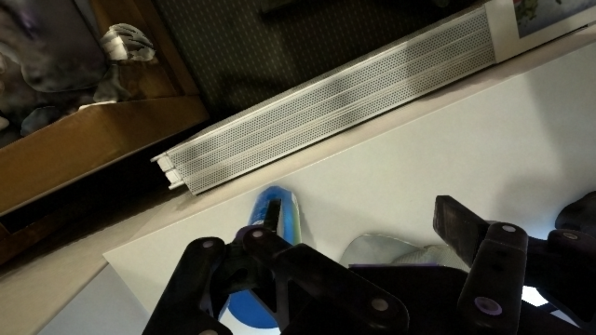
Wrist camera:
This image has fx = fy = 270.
**Question:** Please give the horizontal and the vertical move that line up the jaws with the surface at (x=365, y=247).
(a) right 0.084 metres, then up 0.205 metres (b) left 0.084 metres, then up 0.205 metres (c) left 0.084 metres, then down 0.205 metres (d) right 0.084 metres, then down 0.205 metres
**Answer:** d

**Question:** Tell me the sideways offset of the surface at (x=238, y=312) relative to the end effector.
(a) right 0.093 metres (b) left 0.093 metres
**Answer:** b

**Question:** Where does the surface at (x=257, y=202) sit laterally compared with the fingertips?
(a) right 0.096 metres (b) left 0.096 metres
**Answer:** b

**Question:** How far is it, along the gripper's heading, from the fingertips to the surface at (x=365, y=247)?
(a) 0.269 metres (b) 0.160 metres
**Answer:** a

**Question:** What advance is still needed to bring the fingertips level with the surface at (x=238, y=312)?
(a) 0.014 metres (b) 0.057 metres (c) 0.029 metres (d) 0.113 metres
**Answer:** b

**Question:** In the wrist cam, what up/down offset separates the end effector's pointing axis from the surface at (x=238, y=312)?
(a) down 0.141 metres (b) up 0.141 metres
**Answer:** a

